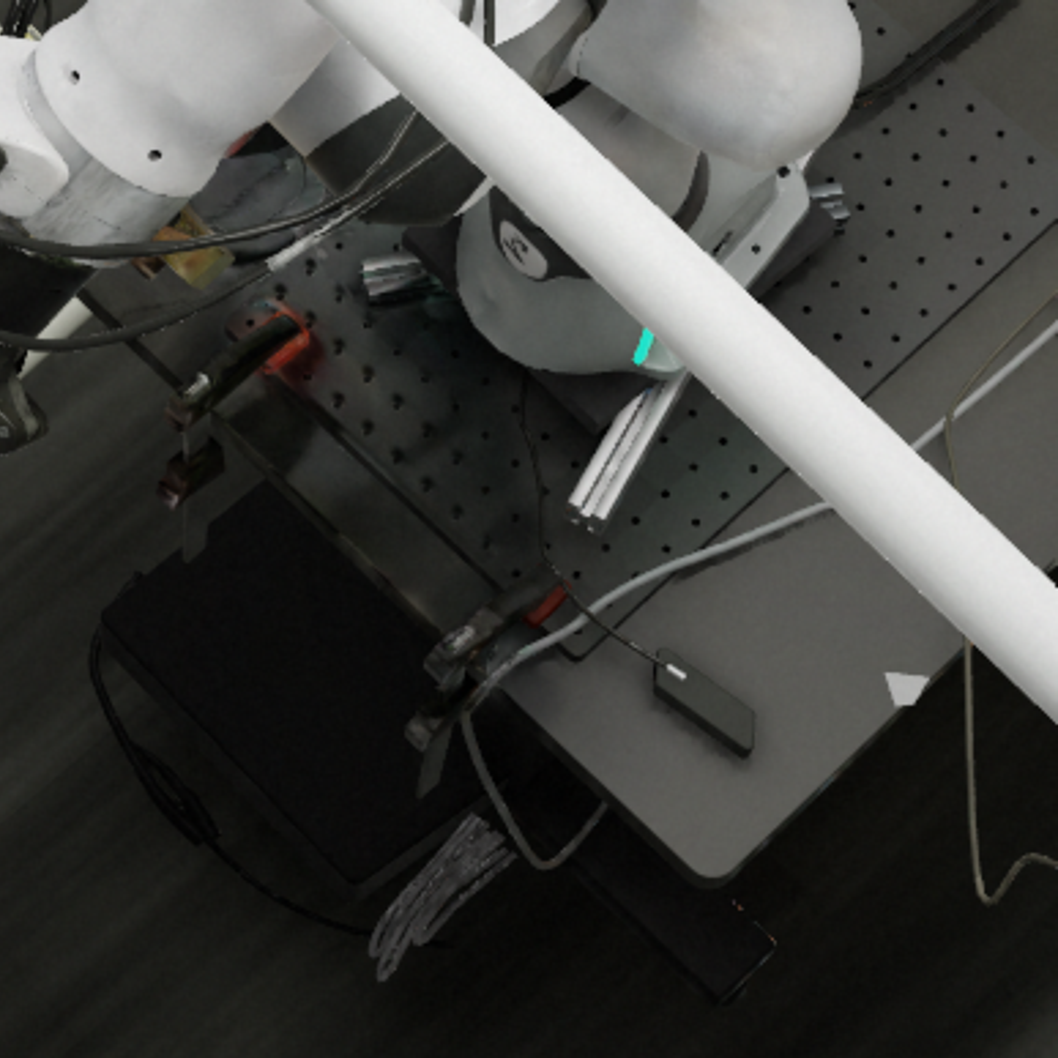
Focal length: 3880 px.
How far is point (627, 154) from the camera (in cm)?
212.1
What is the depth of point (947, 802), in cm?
322.2
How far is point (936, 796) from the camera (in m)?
3.224
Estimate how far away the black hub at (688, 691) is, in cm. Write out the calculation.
True span: about 7.3 cm
Edge pixels: (653, 666), (754, 739)
Span in the image = sqrt((754 - 653)^2 + (739 - 666)^2) = 125 px
Distance from the camera = focal length * true span / span in the image = 3880 * 7.3 / 125 = 226.6 cm
